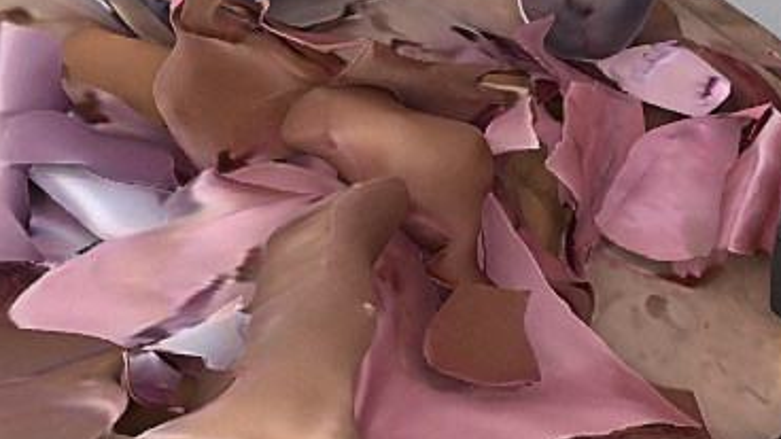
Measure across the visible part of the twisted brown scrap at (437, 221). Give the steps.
True span ≈ 18.0 cm
Opposite edges: (348, 82), (540, 381)
Span in the image = √((540 − 348)² + (381 − 82)²) = 355 px
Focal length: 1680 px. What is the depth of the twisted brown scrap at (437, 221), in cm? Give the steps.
Distance = focal length × true span ÷ span in the image = 1680 × 18.0 ÷ 355 = 85.2 cm
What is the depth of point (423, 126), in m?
0.842
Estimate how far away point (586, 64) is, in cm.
102.2
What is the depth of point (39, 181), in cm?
78.5
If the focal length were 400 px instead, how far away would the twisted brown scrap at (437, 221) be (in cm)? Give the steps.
Distance = focal length × true span ÷ span in the image = 400 × 18.0 ÷ 355 = 20.3 cm
